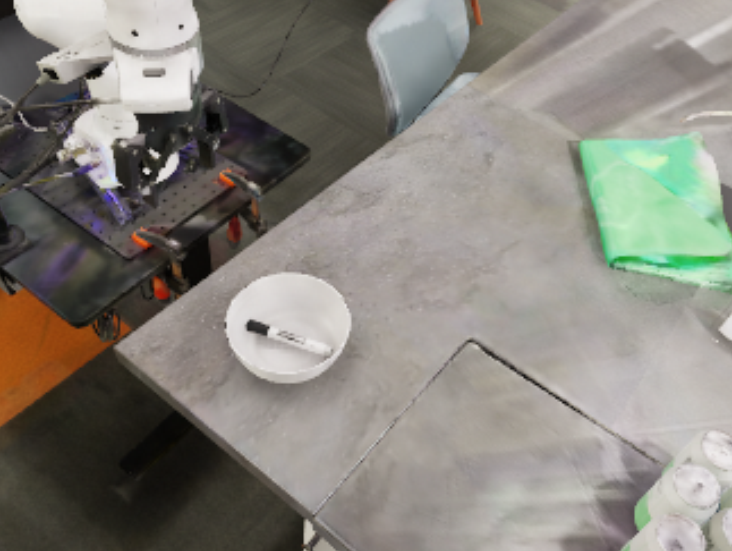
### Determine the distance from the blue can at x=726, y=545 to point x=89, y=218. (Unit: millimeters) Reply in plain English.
The estimated distance from point x=89, y=218 to the blue can at x=726, y=545 is 1130 mm.

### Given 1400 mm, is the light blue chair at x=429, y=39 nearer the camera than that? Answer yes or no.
no

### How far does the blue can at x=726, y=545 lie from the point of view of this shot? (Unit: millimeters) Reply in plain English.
Looking through the camera, the blue can at x=726, y=545 is about 759 mm away.

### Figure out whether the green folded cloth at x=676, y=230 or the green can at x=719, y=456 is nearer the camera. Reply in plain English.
Between the green can at x=719, y=456 and the green folded cloth at x=676, y=230, the one more in the foreground is the green can.

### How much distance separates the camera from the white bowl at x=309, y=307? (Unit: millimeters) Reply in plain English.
In this image, the depth of the white bowl at x=309, y=307 is roughly 1048 mm.

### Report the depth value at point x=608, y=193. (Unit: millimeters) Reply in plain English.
The camera sees point x=608, y=193 at a depth of 1252 mm.

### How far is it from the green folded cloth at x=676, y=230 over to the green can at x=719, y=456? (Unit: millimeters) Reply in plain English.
Taking depth into account, the green folded cloth at x=676, y=230 and the green can at x=719, y=456 are 490 mm apart.

